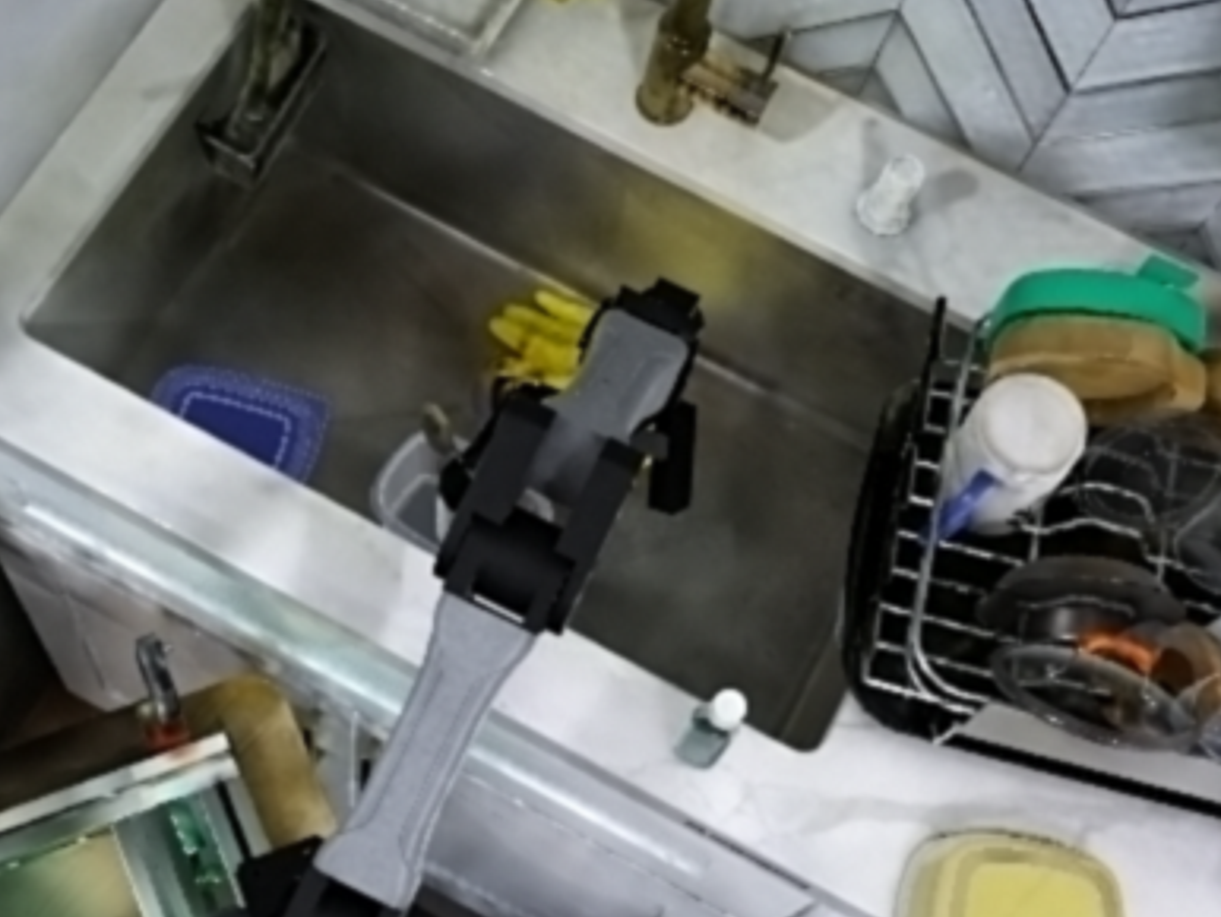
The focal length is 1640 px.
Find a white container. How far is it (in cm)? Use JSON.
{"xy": [1010, 441], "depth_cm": 114.4}
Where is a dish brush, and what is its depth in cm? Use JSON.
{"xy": [279, 7], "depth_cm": 140.5}
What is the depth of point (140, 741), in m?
1.376
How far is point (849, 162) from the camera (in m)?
1.386
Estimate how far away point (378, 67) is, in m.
1.464
